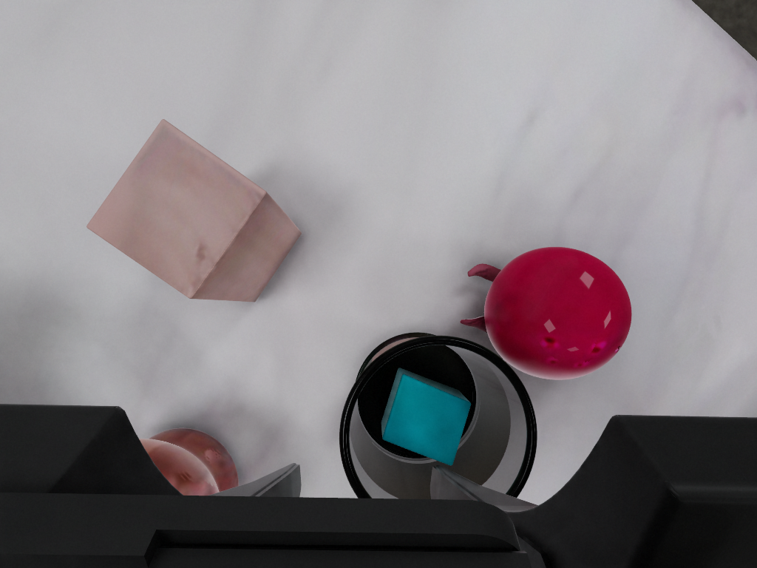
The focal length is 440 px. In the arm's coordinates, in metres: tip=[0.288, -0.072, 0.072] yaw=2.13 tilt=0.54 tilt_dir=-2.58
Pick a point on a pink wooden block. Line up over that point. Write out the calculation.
Pink wooden block: pixel (214, 238)
Spot straight below the gripper: (367, 394)
Gap right in the image ≈ -0.072 m
Gap up in the image ≈ 0.087 m
Image right, in the arm's axes = (cos(yaw), sin(yaw)) = (cos(2.13), sin(2.13)) = (-0.531, 0.848)
Image up, in the arm's axes = (-sin(yaw), cos(yaw)) = (-0.848, -0.531)
Move = gap right · image right + gap up · image up = -0.072 · (-0.531, 0.848) + 0.087 · (-0.848, -0.531) = (-0.036, -0.107) m
New position = tip + move = (0.288, -0.072) + (-0.036, -0.107) = (0.252, -0.179) m
Distance to move = √((-0.036)² + (-0.107)²) = 0.113 m
Lined up before moving (within 0.02 m)? 0.113 ≥ 0.02, so no
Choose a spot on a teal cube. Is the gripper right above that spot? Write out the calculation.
Teal cube: pixel (428, 425)
Spot straight below the gripper: (367, 394)
Gap right in the image ≈ 0.036 m
Gap up in the image ≈ -0.009 m
Image right, in the arm's axes = (cos(yaw), sin(yaw)) = (cos(2.13), sin(2.13)) = (-0.531, 0.848)
Image up, in the arm's axes = (-sin(yaw), cos(yaw)) = (-0.848, -0.531)
Move = gap right · image right + gap up · image up = 0.036 · (-0.531, 0.848) + (-0.009) · (-0.848, -0.531) = (-0.011, 0.035) m
New position = tip + move = (0.288, -0.072) + (-0.011, 0.035) = (0.277, -0.037) m
Distance to move = √((-0.011)² + 0.035²) = 0.037 m
Lined up (within 0.02 m)? 0.037 ≥ 0.02, so no
